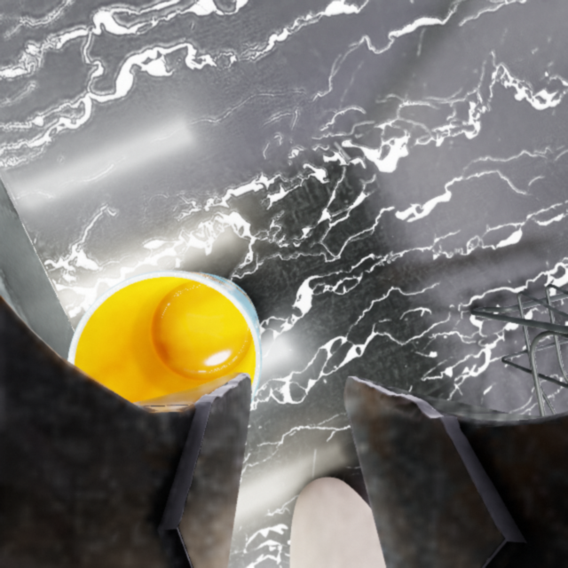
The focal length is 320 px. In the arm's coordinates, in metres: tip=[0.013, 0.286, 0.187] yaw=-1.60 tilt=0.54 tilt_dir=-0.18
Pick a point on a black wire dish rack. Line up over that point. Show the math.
Black wire dish rack: pixel (558, 329)
Where the gripper would land: (273, 318)
Gap right in the image ≈ 0.162 m
Gap up in the image ≈ 0.003 m
Image right, in the arm's axes = (cos(yaw), sin(yaw)) = (cos(-1.60), sin(-1.60)) = (-0.029, -1.000)
Image up, in the arm's axes = (-sin(yaw), cos(yaw)) = (1.000, -0.029)
Move = gap right × image right + gap up × image up = 0.162 × (-0.029, -1.000) + 0.003 × (1.000, -0.029) = (-0.002, -0.162) m
Target = tip + move = (0.013, 0.286) + (-0.002, -0.162) = (0.011, 0.124) m
Length of the move = √((-0.002)² + (-0.162)²) = 0.162 m
Lined up already (within 0.02 m)? 0.162 ≥ 0.02, so no
